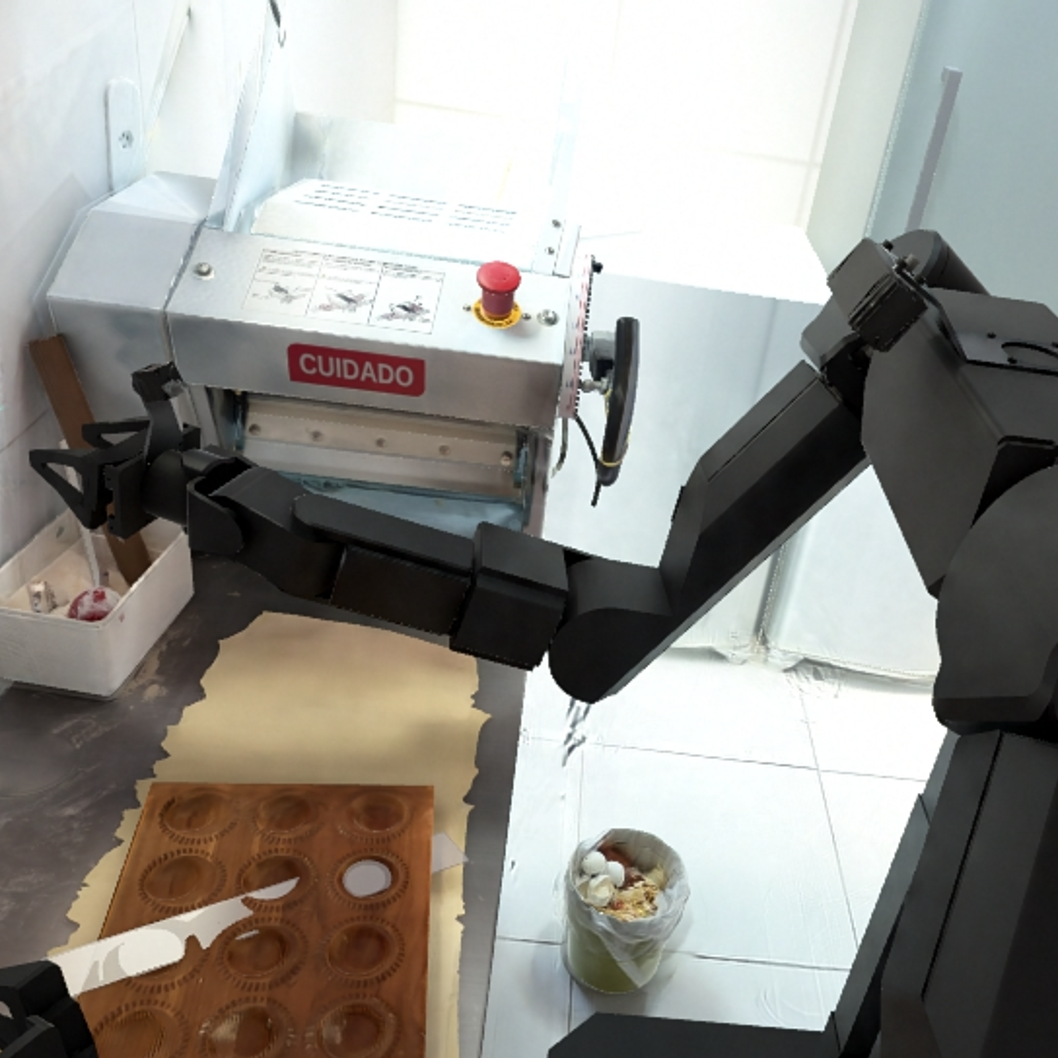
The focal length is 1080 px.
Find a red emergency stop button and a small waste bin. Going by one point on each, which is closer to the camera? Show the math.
Red emergency stop button: at (493, 298), depth ≈ 99.8 cm
Small waste bin: at (623, 952), depth ≈ 169.6 cm
Comparison: 99.8 < 169.6
Answer: red emergency stop button
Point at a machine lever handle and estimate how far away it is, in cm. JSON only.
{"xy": [611, 352], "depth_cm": 105.7}
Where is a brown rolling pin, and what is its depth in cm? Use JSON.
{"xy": [69, 417], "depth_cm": 99.5}
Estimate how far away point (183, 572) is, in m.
1.075
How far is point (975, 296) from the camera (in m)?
0.766
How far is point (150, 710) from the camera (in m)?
0.964
